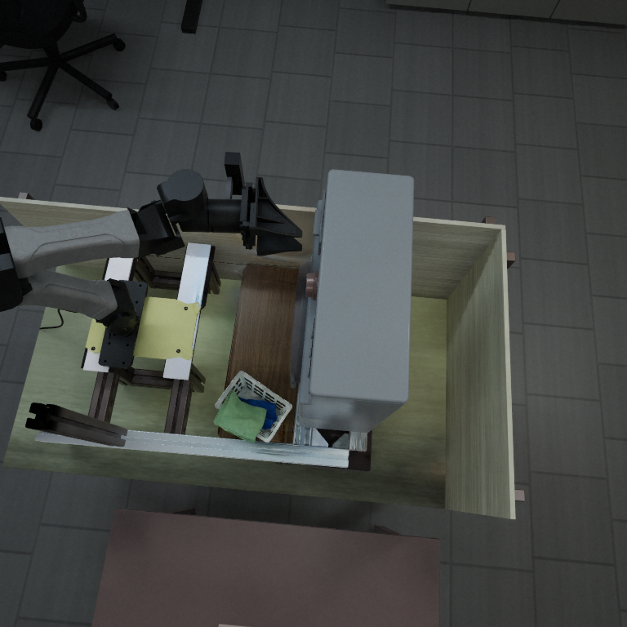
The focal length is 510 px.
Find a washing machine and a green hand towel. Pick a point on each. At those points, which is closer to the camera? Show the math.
Washing machine: at (377, 301), depth ≈ 77.8 cm
Green hand towel: at (244, 417), depth ≈ 113.2 cm
Compare the depths: 77.8 < 113.2
Closer: washing machine
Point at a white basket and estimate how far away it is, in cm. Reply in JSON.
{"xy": [246, 393], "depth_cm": 120.6}
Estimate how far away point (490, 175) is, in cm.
243.2
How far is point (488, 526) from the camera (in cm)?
193.7
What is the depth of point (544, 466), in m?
2.011
